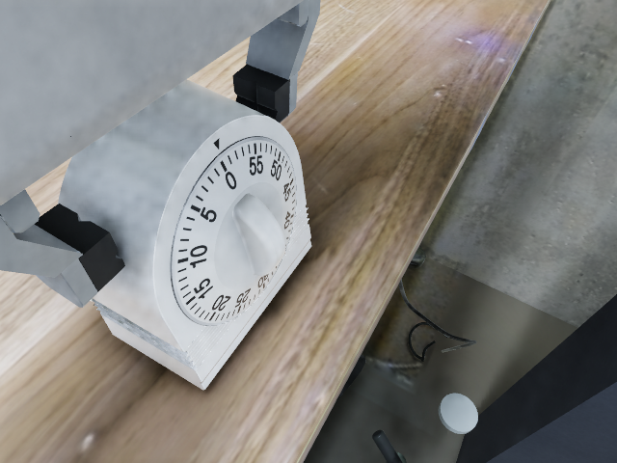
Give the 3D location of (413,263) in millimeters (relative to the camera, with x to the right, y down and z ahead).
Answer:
(300, 93, 1247)

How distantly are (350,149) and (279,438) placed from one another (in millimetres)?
161

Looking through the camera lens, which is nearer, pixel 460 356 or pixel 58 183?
pixel 58 183

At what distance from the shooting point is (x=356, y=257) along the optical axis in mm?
205

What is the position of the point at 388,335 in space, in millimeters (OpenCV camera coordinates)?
(207, 270, 1132)

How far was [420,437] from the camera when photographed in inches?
38.44

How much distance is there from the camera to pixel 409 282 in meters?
1.241

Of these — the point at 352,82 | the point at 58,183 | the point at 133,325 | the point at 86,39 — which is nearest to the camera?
the point at 86,39

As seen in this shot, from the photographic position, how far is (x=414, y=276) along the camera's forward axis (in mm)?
1255

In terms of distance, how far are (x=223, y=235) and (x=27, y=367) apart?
0.100m

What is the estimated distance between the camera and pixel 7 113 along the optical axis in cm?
6.2

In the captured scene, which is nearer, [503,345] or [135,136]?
[135,136]

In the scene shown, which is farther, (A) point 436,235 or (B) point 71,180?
(A) point 436,235

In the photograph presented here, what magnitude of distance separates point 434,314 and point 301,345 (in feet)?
3.527

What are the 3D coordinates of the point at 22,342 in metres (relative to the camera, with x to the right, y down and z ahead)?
(-0.112, 0.043, 0.170)

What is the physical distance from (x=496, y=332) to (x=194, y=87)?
119.1cm

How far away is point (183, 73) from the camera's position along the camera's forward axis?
91mm

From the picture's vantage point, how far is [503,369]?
1.088 m

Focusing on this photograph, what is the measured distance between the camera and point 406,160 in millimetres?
251

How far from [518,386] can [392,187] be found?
694 mm

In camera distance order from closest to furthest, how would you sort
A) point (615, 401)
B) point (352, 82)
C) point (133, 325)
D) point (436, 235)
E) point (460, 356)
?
point (133, 325), point (352, 82), point (615, 401), point (460, 356), point (436, 235)

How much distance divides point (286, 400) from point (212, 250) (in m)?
0.069

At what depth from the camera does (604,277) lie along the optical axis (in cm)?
103.6
